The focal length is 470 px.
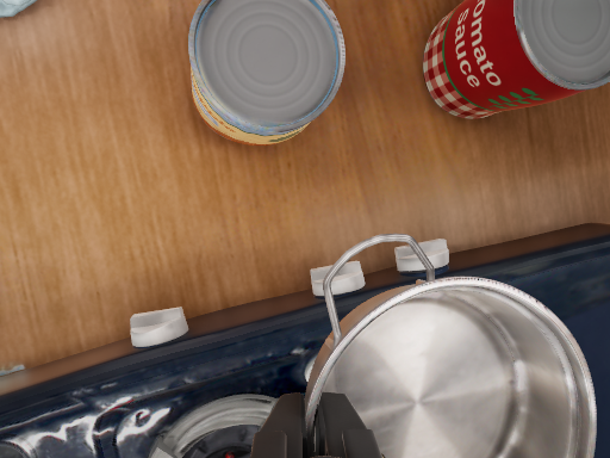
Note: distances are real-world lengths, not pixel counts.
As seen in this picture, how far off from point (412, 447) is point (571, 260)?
5.58 inches

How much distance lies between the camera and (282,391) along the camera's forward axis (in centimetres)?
21.9

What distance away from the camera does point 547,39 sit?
200 millimetres

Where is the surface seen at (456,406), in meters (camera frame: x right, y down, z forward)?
(0.058, 0.068, 0.178)

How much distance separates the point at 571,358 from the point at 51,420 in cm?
20.2

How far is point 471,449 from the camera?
179mm

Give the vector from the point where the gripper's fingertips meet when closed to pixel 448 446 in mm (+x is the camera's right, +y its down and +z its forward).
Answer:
(53, 17, 21)

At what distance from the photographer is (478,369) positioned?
0.179m

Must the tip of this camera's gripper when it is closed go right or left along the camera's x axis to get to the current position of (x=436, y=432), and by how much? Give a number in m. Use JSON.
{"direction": "right", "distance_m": 0.048}

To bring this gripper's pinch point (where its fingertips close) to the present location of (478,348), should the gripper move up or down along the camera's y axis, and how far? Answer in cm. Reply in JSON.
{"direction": "up", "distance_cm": 2.0}

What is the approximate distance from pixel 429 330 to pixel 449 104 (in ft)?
0.489

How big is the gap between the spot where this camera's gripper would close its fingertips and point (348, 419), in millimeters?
30

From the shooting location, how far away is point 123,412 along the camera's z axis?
0.667ft

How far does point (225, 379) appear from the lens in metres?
0.212

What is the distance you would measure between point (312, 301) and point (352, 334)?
0.098 meters

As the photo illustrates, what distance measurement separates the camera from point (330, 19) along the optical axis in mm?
203

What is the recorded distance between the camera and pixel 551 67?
0.661ft

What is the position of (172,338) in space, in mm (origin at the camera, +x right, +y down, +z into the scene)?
(-61, 50, 214)

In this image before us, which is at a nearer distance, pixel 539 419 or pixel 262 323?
pixel 539 419

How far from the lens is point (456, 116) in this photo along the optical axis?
0.912 ft

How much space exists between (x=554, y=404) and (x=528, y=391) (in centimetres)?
1.3

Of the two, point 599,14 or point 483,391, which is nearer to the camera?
point 483,391

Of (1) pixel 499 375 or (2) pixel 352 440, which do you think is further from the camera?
(1) pixel 499 375

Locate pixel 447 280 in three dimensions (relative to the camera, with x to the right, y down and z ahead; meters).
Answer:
(0.043, 0.016, 0.142)

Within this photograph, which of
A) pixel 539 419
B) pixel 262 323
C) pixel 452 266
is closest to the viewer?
pixel 539 419

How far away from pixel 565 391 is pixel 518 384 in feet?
0.072

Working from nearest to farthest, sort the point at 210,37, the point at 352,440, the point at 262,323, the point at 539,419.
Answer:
the point at 352,440, the point at 539,419, the point at 210,37, the point at 262,323
